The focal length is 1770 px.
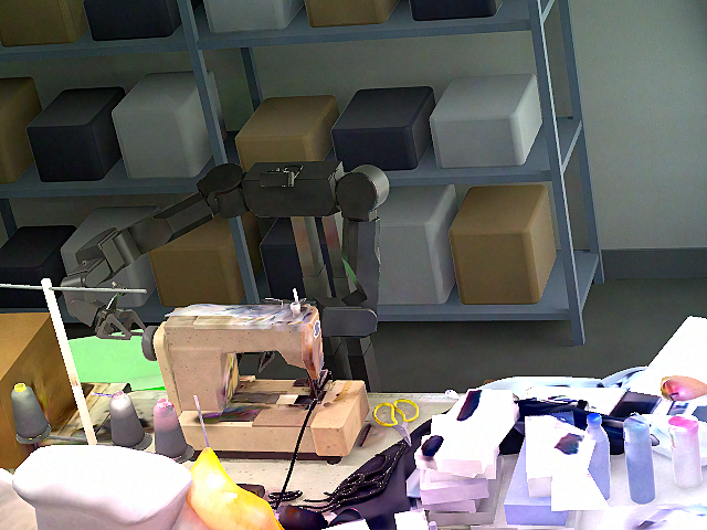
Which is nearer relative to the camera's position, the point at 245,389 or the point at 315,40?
the point at 245,389

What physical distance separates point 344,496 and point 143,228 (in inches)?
41.08

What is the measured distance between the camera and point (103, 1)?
19.974ft

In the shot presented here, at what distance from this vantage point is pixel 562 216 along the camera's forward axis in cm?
594.2

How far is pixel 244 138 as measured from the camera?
6210mm

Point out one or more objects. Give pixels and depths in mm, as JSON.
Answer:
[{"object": "black looped cord", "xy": [339, 493], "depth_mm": 4341}, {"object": "thread cone", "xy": [175, 440], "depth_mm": 4334}]

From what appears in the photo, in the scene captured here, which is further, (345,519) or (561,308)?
(561,308)

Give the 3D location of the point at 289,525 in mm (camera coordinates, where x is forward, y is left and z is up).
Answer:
(4227, 151, -620)

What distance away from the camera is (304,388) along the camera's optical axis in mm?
4590

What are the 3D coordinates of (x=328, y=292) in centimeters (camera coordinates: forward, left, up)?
(519.4, 7.3, -7.9)

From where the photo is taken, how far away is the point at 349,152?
6112 mm

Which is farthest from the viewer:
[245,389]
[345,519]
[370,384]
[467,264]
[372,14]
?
[467,264]

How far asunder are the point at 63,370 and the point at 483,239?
1.77 meters

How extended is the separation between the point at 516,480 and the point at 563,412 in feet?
0.73

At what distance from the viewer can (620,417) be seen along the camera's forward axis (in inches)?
169.83

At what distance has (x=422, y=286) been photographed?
20.681 feet

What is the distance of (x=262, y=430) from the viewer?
448.1 centimetres

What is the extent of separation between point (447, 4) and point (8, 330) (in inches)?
72.56
